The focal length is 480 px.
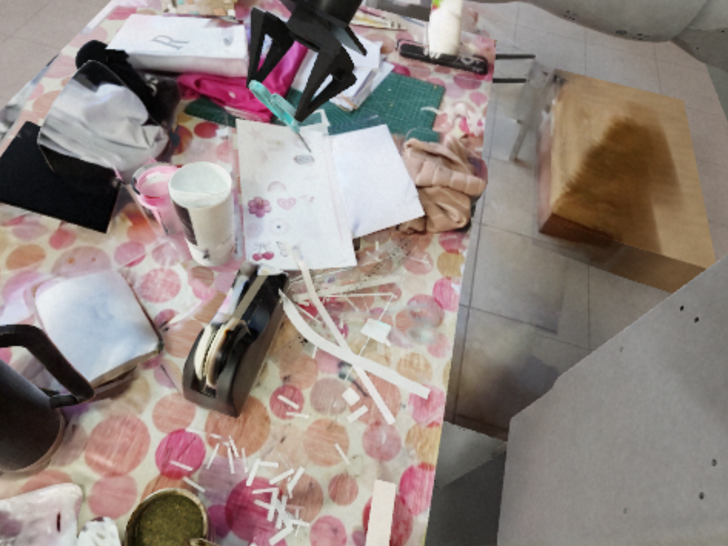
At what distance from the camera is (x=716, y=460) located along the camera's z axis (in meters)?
0.303

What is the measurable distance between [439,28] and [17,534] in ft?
3.664

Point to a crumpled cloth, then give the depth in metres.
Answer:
[122, 137], 0.775 metres

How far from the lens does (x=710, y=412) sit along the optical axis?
0.320 m

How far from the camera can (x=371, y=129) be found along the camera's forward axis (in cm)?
89.5

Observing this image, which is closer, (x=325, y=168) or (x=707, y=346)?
(x=707, y=346)

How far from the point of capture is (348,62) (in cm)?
49.6

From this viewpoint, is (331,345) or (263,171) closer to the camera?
(331,345)

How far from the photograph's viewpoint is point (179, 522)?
47.9cm

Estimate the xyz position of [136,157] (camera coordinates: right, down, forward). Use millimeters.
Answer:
(-383, -194, 780)

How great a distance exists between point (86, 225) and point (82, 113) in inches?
8.06

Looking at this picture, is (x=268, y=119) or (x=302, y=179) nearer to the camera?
(x=302, y=179)

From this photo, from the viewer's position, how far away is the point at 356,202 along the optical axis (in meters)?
0.812

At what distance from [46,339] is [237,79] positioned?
0.683 metres

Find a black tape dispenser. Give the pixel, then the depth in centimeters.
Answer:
(233, 342), 55.8 centimeters

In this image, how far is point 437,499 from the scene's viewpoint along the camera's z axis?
940mm

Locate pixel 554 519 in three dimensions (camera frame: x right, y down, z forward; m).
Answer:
(0.175, 0.228, 0.461)

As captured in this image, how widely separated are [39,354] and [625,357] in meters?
0.531

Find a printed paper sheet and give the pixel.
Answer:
[262,156]

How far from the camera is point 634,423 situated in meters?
0.390
